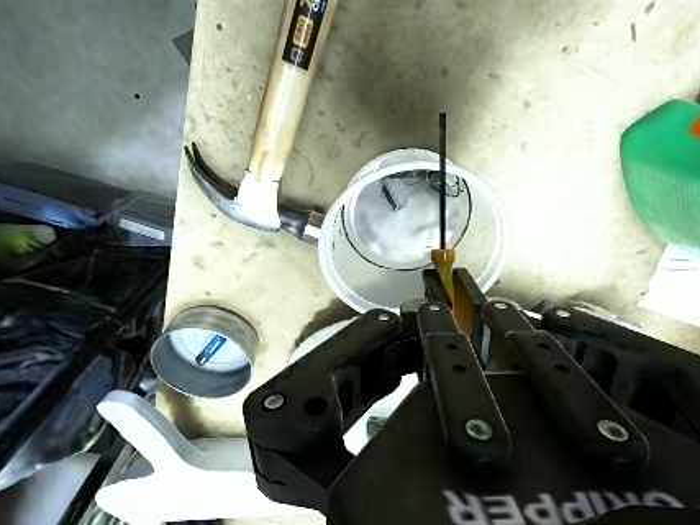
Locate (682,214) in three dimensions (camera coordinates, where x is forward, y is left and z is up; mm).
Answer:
(211, -207, 30)

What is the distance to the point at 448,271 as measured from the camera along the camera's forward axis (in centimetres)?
15.9

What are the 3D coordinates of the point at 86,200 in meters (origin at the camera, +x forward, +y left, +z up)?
(0.957, 0.703, 0.164)

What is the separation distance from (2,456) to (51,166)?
101.8 cm

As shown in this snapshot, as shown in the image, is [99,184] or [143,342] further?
[143,342]

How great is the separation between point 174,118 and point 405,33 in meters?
1.10

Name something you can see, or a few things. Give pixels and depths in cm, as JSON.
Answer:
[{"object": "white dustpan", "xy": [171, 466], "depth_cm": 44.2}, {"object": "small metal dish", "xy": [176, 343], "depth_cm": 33.7}, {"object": "hammer", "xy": [279, 97], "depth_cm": 21.1}, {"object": "small screwdriver", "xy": [441, 261], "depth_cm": 15.7}]

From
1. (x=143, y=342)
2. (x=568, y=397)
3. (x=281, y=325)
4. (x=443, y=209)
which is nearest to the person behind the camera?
(x=568, y=397)

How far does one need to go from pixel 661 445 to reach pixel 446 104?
21.4 cm

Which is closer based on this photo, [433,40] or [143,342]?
[433,40]

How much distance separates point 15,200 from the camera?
893 mm

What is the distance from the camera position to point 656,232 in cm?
25.9

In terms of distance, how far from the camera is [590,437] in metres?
0.06

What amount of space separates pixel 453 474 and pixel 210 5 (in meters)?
0.26

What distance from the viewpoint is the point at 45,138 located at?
3.685ft

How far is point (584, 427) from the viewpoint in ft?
0.22

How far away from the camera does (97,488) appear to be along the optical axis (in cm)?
90.9

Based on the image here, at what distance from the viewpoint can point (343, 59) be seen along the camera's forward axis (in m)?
0.22
